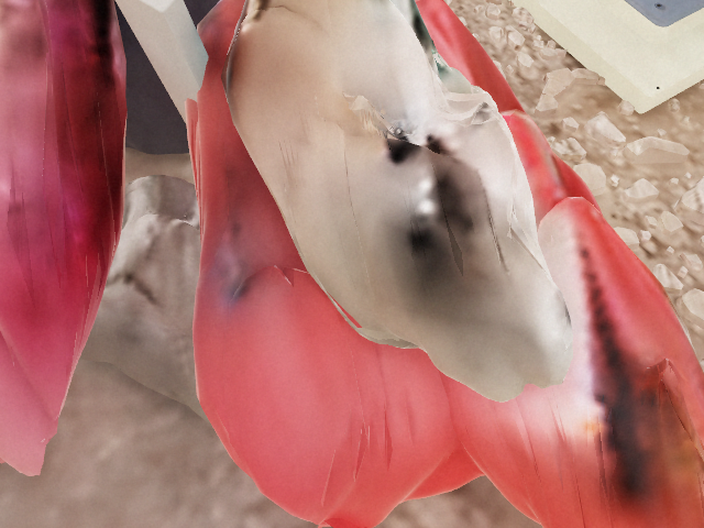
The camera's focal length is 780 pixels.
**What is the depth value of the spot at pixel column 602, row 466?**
34.8 cm.

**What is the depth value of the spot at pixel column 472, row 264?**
33.9 cm.

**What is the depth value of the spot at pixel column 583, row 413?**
34.9 cm.

